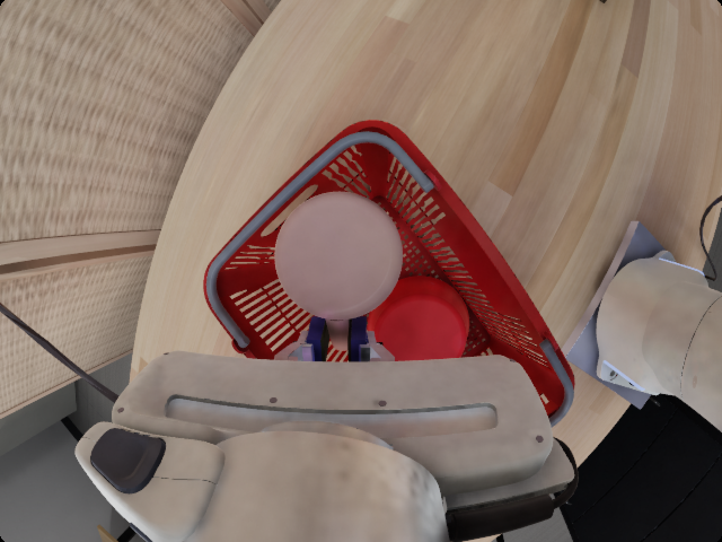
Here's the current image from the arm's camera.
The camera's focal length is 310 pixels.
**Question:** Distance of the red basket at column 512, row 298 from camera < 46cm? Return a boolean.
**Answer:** True

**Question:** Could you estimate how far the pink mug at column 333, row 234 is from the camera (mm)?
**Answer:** 180mm

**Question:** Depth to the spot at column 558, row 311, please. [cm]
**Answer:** 32.3cm

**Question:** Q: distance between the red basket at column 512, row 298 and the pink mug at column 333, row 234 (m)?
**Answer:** 0.133m

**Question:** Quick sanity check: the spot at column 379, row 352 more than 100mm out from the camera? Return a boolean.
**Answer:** True

